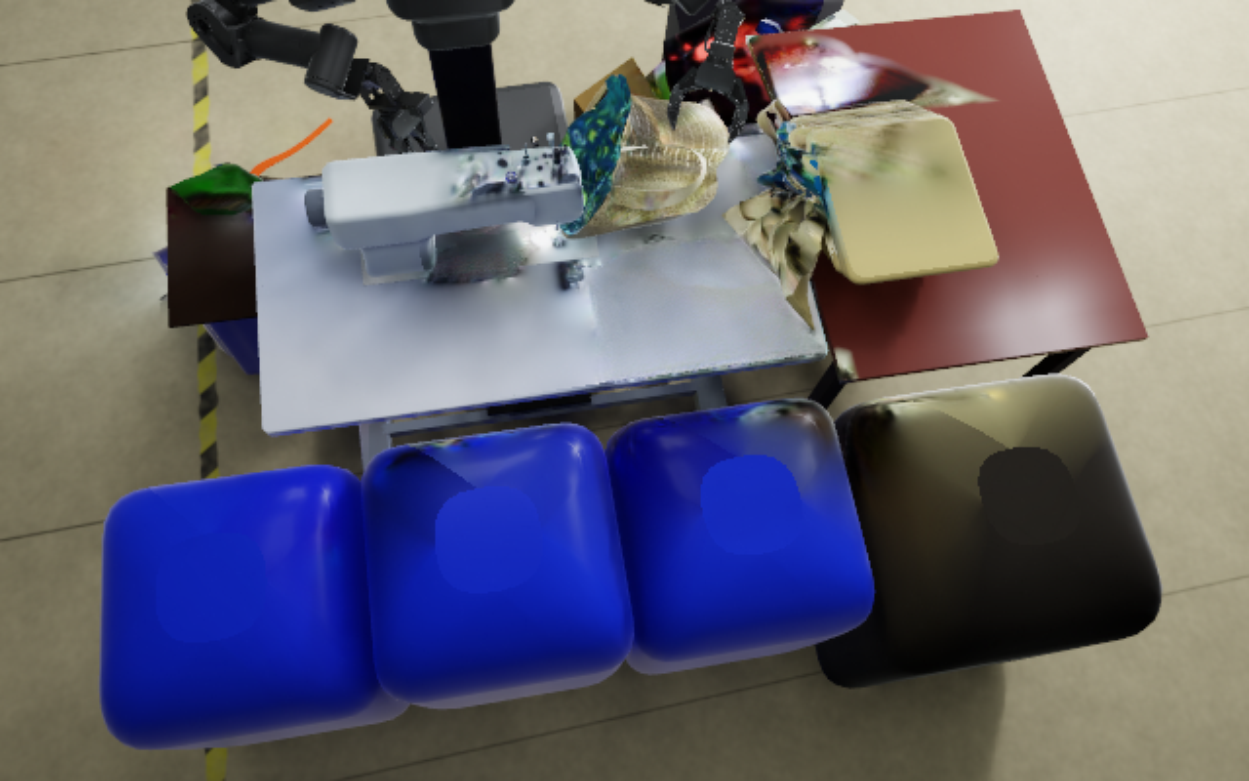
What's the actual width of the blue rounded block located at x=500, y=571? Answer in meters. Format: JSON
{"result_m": 0.49}
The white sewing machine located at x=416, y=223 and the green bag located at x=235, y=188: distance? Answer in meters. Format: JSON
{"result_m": 0.63}
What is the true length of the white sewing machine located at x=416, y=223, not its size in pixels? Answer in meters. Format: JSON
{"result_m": 0.51}
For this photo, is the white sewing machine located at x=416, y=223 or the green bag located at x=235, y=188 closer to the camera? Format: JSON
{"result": "white sewing machine"}
